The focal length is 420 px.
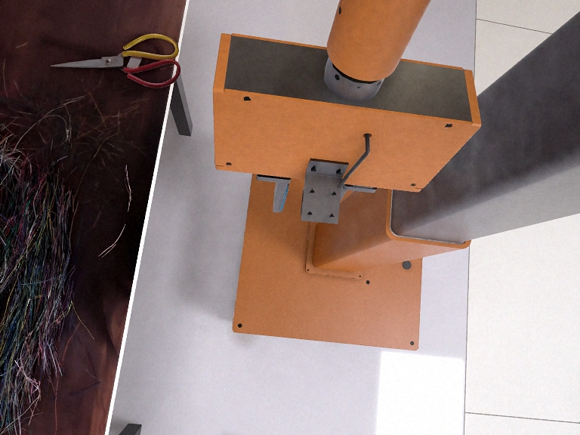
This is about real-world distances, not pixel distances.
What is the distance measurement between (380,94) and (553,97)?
17.7 cm

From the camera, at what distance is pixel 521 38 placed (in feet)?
6.055

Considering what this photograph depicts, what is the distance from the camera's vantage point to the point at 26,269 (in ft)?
2.301

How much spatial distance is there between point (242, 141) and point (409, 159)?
113mm

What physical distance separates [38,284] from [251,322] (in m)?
0.629

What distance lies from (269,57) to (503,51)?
193.0cm

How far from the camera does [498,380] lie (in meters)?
1.552

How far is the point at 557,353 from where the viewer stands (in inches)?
63.01

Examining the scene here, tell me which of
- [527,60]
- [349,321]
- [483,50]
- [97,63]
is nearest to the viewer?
[527,60]

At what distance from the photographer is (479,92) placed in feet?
5.797

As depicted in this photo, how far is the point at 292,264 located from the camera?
126.8 centimetres

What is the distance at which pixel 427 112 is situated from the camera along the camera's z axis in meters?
0.247

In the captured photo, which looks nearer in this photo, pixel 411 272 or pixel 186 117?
pixel 411 272

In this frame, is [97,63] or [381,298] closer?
[97,63]

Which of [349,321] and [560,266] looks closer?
[349,321]

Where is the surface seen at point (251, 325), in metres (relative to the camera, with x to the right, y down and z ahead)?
(-0.112, 0.312, 1.219)

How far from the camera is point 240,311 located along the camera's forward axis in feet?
4.012

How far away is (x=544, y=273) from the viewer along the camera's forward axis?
5.426ft

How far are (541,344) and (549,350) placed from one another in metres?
0.039

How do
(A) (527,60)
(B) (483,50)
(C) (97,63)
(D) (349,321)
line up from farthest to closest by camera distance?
(B) (483,50) > (D) (349,321) > (C) (97,63) > (A) (527,60)

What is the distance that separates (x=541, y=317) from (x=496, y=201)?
57.86 inches

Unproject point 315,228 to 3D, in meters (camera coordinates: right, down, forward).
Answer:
(0.077, 0.033, 1.284)

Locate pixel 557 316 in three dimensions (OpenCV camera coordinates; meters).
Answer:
(1.030, 0.382, 1.628)
